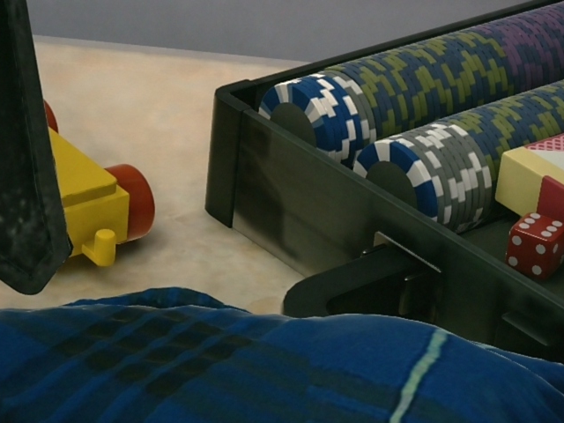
Q1. Check which of the point at (192, 309) and the point at (562, 178) is farther from the camera.
A1. point at (562, 178)

Q2. Who's farther from the camera here, the point at (373, 419) or the point at (344, 306)?
A2. point at (344, 306)

Q3. I'm trying to figure out if the point at (405, 13) or the point at (133, 353) is closer to the camera. Which?
A3. point at (133, 353)

Q4. please estimate depth for the point at (273, 397)
(in inches) Roughly is fine.
A4. 18

Q5. Estimate the true distance between the point at (373, 419) and the point at (133, 353). (in inches) Roughly is fine.
A5. 3

Q6. So how far is the point at (344, 306) from the point at (273, 397) (inches)? Roughly is fine.
A6. 6

Q7. In the actual world, the point at (562, 178) is how far from the point at (405, 13) (inches)? Roughly is fine.
A7. 11

